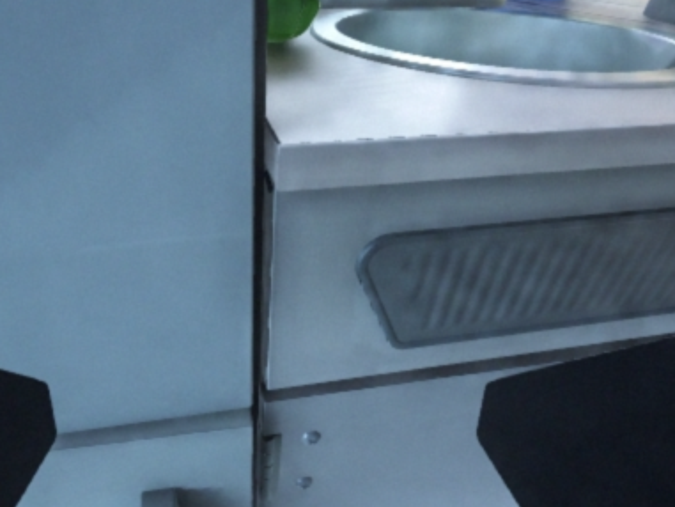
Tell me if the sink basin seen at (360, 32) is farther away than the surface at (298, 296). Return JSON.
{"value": true}
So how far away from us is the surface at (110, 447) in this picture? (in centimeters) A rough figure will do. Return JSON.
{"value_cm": 13}
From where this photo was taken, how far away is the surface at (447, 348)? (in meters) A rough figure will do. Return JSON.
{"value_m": 0.16}
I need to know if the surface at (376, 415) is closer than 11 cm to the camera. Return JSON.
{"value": false}
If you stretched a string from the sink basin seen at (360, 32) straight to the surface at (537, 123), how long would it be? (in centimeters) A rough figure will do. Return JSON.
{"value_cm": 16}
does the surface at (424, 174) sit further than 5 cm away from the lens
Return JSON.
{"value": true}
